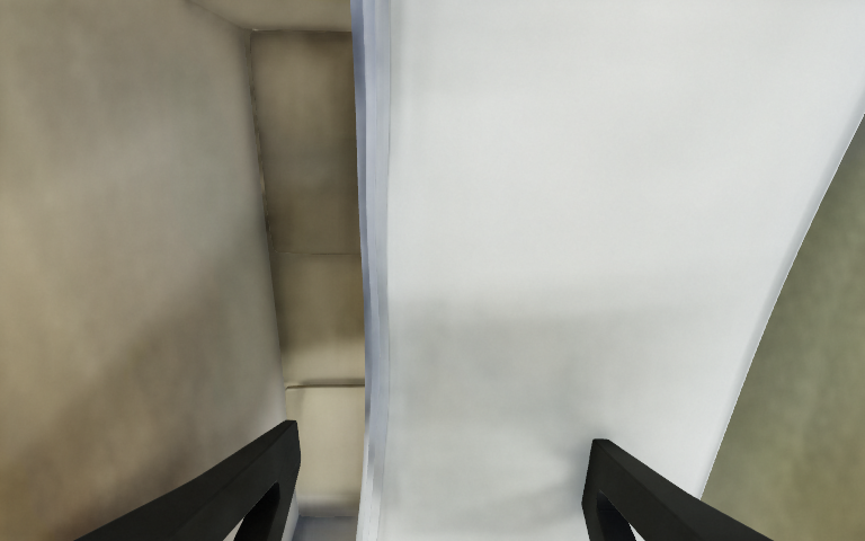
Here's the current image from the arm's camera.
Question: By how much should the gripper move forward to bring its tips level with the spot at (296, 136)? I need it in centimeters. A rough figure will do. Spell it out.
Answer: Six centimetres.

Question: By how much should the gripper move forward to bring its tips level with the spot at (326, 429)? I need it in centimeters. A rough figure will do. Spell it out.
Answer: Six centimetres.

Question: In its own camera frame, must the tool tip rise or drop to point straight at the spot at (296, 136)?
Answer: Up.

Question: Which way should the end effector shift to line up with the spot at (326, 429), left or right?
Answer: Left.

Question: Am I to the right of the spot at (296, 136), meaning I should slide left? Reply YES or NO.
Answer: YES.

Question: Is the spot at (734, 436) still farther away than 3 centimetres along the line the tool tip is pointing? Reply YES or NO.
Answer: NO.

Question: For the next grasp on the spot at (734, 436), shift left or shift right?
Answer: Right.

